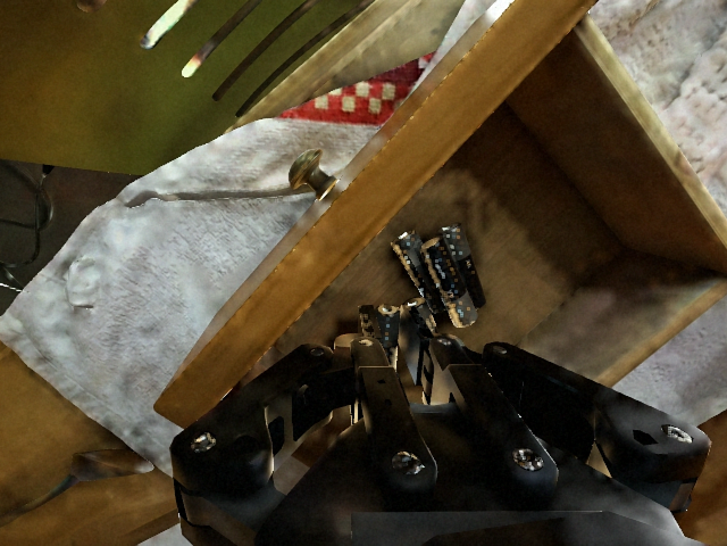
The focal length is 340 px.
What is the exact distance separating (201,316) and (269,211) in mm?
78

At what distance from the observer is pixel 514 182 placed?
0.181 meters

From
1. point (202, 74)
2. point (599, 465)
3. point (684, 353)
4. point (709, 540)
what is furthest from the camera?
point (709, 540)

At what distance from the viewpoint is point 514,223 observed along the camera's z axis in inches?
7.41

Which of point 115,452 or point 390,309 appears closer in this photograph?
point 390,309

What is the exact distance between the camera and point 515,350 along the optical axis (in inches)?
4.91

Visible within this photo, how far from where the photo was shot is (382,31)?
0.174 m

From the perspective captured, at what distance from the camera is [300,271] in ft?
0.383

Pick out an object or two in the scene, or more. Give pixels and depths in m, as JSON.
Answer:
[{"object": "spoon", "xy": [105, 465], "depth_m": 0.227}, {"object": "battery", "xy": [462, 308], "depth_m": 0.177}]

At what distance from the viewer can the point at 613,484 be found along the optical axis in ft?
0.252

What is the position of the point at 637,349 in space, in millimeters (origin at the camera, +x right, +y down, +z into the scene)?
(121, 34, 158)

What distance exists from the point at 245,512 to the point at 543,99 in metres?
0.176

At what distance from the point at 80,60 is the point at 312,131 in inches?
5.81

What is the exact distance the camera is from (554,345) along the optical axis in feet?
0.626

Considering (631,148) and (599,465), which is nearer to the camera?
(599,465)

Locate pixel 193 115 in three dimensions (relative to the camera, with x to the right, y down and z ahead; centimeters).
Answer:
(-15.0, -13.9, 29.2)

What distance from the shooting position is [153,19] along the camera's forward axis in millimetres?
198

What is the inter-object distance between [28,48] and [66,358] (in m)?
0.171
